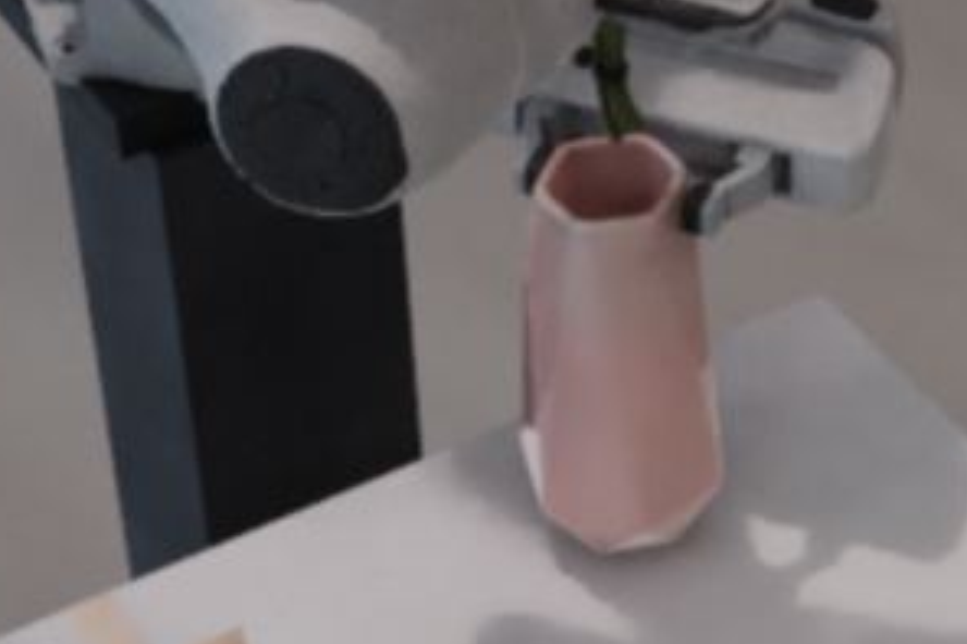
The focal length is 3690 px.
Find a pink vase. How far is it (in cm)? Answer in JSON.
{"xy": [609, 259], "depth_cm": 159.8}
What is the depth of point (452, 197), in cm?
312.5
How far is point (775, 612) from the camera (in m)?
1.69
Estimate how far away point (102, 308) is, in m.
2.13
